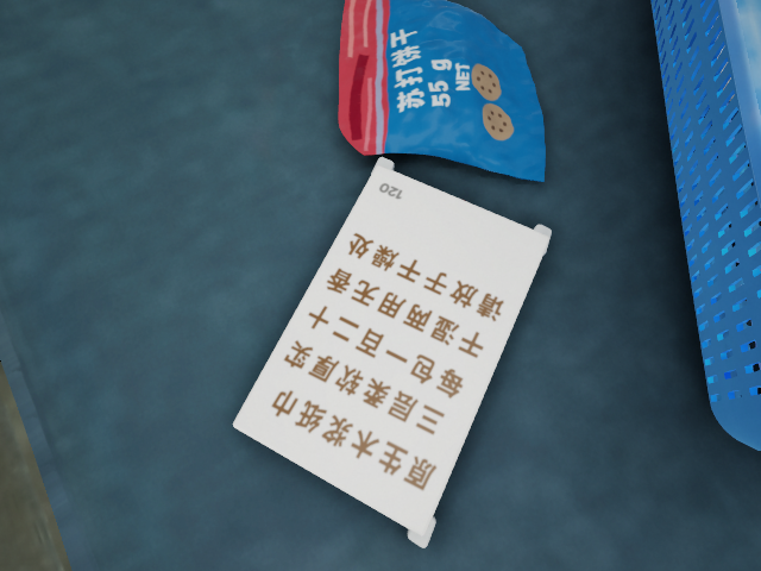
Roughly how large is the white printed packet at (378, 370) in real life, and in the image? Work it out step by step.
Real size ≈ 14.4 cm
Edge pixels: (330, 483), (453, 196)
Apparent size = √((453 - 330)² + (483 - 196)²) = 312 px
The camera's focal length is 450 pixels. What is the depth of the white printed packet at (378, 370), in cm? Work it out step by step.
Distance = focal length · real size / apparent size = 450 · 14.4 / 312 = 20.8 cm
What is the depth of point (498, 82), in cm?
24.6
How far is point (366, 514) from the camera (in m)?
0.197
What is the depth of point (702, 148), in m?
0.191
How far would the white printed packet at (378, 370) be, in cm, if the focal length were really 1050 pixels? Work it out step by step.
Distance = focal length · real size / apparent size = 1050 · 14.4 / 312 = 48.5 cm
